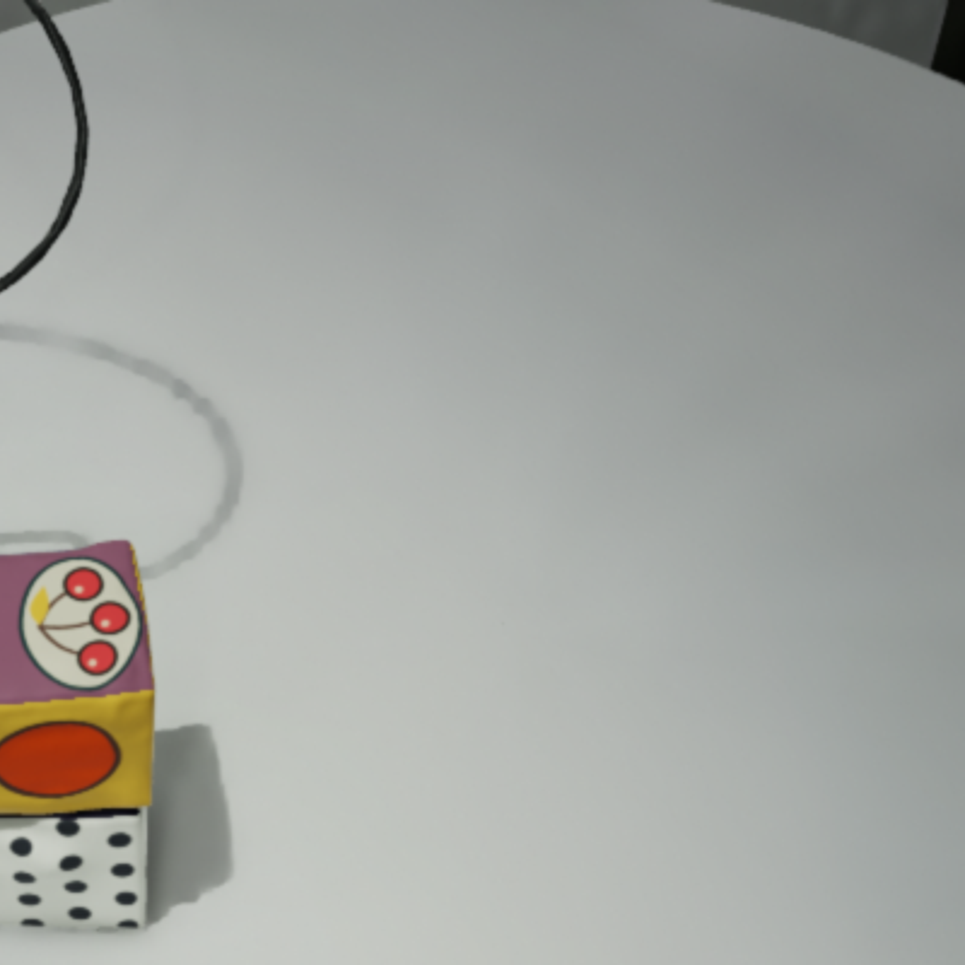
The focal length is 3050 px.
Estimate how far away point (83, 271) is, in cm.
156.9
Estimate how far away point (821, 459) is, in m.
1.515
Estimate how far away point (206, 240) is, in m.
1.591
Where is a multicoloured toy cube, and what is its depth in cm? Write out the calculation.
Pixel: (71, 623)
Edge pixels: (46, 552), (53, 812)
Size in the image = sqrt((53 - 46)^2 + (812 - 552)^2) = 260 px
Actual size: about 10.5 cm
Distance from the camera = focal length * actual size / size in the image = 3050 * 10.5 / 260 = 123.2 cm
